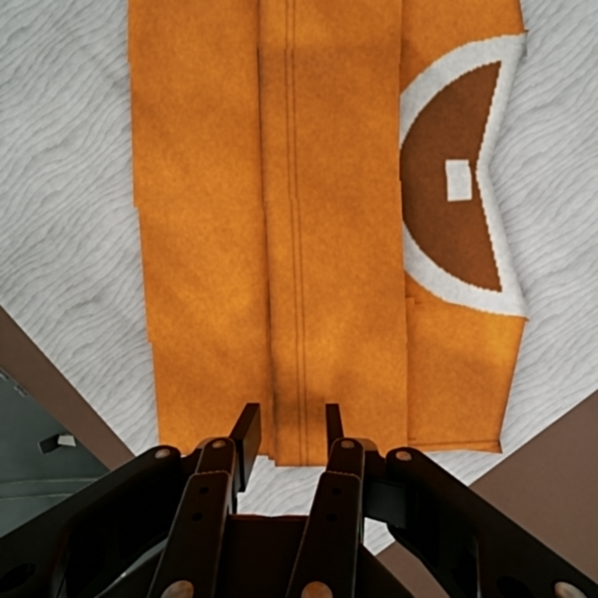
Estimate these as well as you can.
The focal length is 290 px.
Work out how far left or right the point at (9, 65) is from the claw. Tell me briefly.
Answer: Looks like 165 millimetres left.
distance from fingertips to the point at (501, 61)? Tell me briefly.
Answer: Roughly 222 millimetres.
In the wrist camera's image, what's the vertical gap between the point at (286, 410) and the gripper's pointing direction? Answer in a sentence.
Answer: Move 2 millimetres up.
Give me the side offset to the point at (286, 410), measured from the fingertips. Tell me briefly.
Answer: Approximately 4 millimetres left.
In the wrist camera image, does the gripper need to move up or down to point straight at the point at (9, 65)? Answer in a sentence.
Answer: Move the hand up.
